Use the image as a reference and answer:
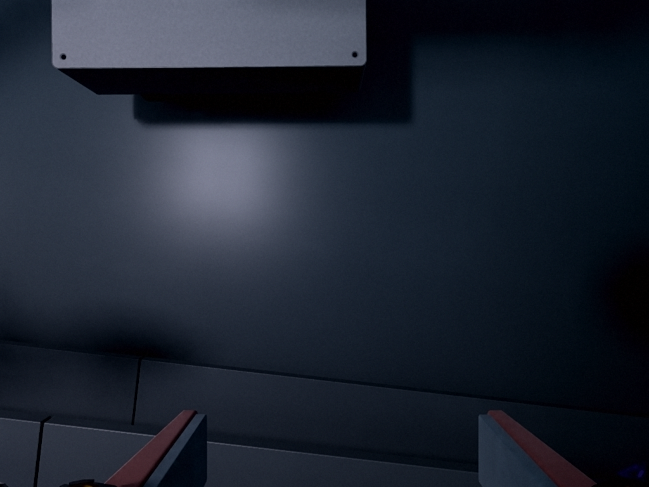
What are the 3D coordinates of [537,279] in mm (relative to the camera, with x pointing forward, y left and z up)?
(1458, -517, -87)

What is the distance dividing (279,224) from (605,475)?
94.4cm

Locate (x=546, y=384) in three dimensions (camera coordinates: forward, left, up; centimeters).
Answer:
(146.0, -53.9, -34.2)

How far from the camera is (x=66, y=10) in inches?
41.83

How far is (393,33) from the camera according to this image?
145.5cm

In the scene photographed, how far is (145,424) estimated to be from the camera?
4.468 ft

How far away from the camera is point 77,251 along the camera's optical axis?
146.0 cm

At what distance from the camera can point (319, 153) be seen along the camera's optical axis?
145.7 cm

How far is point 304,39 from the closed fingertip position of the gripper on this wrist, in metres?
0.970

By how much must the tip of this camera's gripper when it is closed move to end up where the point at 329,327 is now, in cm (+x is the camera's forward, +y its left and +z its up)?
(127.2, -0.6, -14.5)

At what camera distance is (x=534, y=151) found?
1456 millimetres

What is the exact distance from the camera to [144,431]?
90.2 cm

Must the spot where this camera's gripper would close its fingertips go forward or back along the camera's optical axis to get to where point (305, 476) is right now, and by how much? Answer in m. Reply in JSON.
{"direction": "forward", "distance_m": 0.703}

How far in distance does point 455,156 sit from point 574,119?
302 millimetres

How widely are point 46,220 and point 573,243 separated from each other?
1278 millimetres

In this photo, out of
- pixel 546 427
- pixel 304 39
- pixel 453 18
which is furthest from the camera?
pixel 453 18

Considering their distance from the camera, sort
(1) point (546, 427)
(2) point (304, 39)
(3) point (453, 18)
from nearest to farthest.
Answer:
(2) point (304, 39) → (1) point (546, 427) → (3) point (453, 18)

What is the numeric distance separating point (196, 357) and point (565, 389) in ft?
2.948

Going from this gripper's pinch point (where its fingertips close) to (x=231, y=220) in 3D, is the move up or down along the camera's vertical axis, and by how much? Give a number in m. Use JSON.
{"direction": "up", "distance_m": 0.115}

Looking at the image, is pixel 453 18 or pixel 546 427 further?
pixel 453 18

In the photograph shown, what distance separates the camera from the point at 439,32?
1.455 meters

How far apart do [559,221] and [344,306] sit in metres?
0.561

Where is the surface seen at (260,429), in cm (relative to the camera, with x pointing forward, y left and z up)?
(136.1, 14.4, -42.1)

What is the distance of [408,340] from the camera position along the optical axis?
1.460 m

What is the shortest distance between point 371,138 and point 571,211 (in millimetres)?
516

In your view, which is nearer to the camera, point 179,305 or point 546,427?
point 546,427

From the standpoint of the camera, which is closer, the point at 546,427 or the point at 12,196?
the point at 546,427
